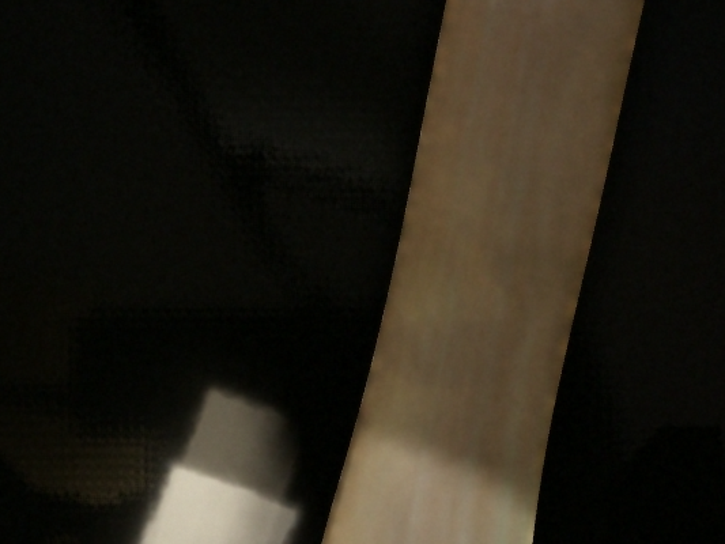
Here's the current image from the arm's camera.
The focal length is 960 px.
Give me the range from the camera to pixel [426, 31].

4 inches

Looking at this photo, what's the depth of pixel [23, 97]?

4 inches

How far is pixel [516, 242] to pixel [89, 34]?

2 inches

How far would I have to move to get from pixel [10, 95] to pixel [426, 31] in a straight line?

2 inches

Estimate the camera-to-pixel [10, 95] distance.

4 inches

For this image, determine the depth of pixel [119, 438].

4 inches

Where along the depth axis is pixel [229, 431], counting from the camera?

4 inches

